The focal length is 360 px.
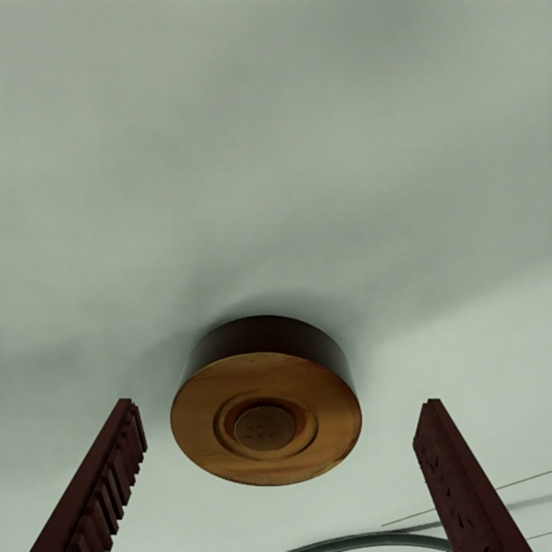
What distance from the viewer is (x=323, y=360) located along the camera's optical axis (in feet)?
0.459

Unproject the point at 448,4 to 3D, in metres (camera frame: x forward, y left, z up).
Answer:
(0.107, -0.051, 0.080)

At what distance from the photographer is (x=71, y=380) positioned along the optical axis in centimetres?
17.6

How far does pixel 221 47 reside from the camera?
11.2cm

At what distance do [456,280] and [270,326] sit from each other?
79 mm

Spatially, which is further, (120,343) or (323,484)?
(323,484)

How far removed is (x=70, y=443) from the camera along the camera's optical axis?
7.77 inches

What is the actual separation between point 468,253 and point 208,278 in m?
0.105

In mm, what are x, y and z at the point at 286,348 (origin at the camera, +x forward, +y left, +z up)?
(137, -4, -27)

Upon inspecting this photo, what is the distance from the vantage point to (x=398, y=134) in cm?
12.4

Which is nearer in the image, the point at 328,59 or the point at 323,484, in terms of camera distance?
the point at 328,59

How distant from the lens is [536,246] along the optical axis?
14.3 centimetres

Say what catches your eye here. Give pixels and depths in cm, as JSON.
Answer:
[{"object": "brown wooden lid", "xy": [254, 381], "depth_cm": 14.0}, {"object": "thick dark cable", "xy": [422, 539], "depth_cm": 22.7}]

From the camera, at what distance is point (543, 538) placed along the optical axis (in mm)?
240

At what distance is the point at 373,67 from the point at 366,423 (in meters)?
0.162

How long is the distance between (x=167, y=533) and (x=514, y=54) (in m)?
0.305

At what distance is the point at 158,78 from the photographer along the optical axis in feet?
0.381

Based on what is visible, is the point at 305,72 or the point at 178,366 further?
the point at 178,366
